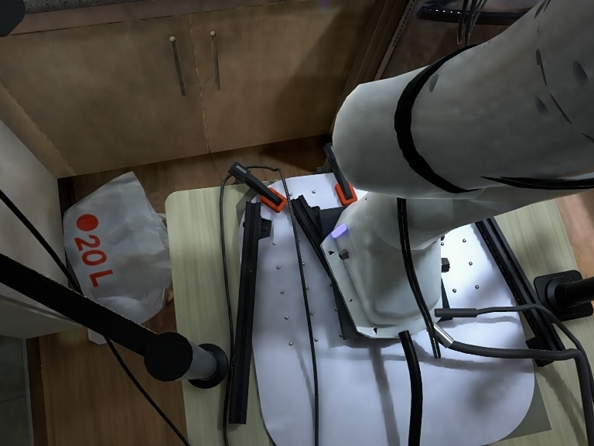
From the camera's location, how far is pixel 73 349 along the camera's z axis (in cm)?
145.2

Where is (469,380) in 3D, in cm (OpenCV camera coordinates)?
(26.7, 24.4, 75.3)

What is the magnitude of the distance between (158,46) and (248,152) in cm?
69.4

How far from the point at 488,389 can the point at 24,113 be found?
1141mm

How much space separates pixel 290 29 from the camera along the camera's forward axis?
1080 millimetres

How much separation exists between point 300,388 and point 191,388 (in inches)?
6.31

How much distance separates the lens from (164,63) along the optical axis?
1.091m

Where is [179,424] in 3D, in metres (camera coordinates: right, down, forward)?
(-0.344, 0.591, 1.423)

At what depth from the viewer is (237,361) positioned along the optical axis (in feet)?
2.293

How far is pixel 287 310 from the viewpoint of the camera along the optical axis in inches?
29.69

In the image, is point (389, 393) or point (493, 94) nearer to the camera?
point (493, 94)

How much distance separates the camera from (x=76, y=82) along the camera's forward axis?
3.544ft

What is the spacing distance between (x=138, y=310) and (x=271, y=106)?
2.217 ft

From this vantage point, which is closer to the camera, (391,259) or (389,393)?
(391,259)

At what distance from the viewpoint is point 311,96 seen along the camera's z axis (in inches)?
54.31

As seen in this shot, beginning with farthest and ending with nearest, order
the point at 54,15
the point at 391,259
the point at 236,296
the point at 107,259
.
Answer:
the point at 107,259, the point at 54,15, the point at 236,296, the point at 391,259

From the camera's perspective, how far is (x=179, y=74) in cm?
108.1

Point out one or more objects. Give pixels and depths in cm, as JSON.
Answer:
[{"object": "cabinet door", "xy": [151, 70], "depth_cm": 110.4}]
